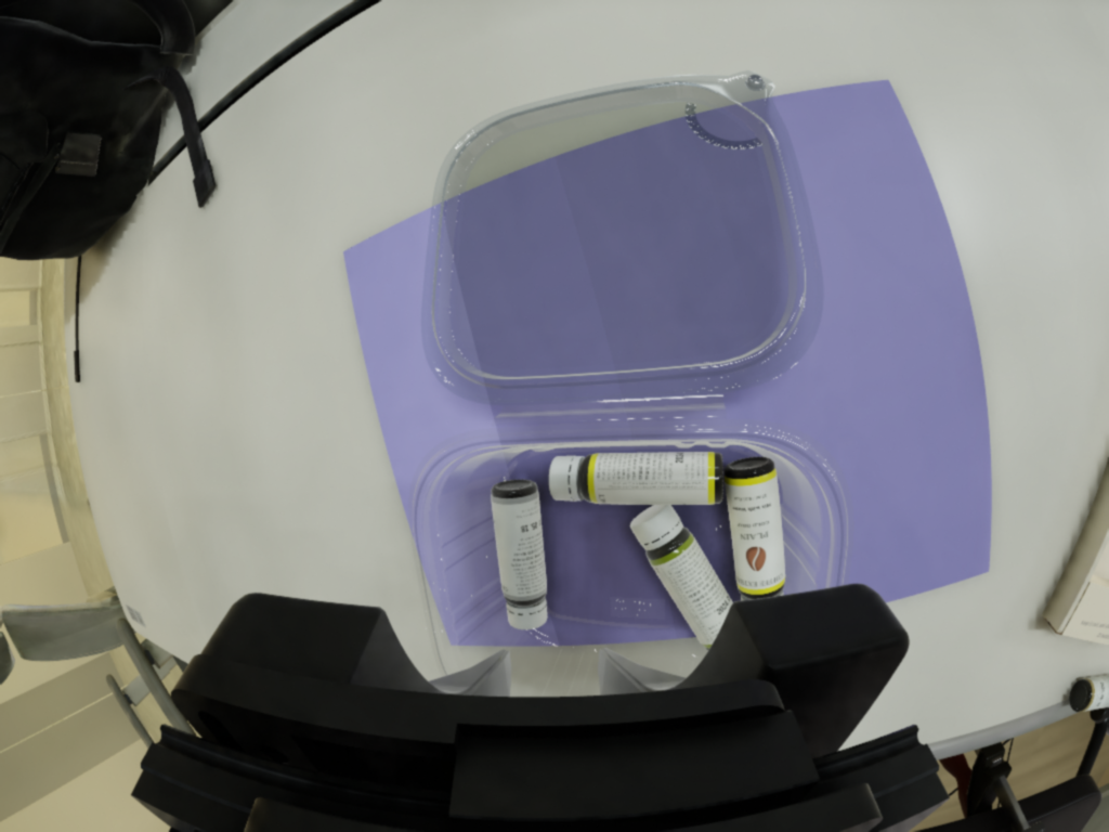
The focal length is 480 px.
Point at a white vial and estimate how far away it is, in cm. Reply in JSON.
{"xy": [516, 571], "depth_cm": 23.0}
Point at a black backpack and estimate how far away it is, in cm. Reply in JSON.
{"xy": [92, 158], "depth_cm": 26.8}
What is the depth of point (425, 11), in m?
0.23
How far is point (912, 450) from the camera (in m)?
0.18
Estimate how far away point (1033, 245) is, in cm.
14.6
